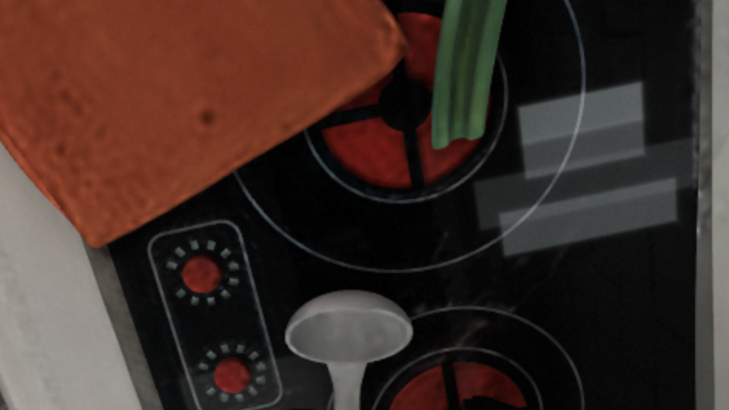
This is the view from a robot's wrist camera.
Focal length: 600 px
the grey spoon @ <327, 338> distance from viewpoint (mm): 192
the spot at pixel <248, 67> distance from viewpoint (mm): 161
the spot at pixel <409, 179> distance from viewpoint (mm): 182
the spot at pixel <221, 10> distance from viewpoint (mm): 157
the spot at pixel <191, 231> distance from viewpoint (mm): 180
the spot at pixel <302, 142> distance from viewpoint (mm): 176
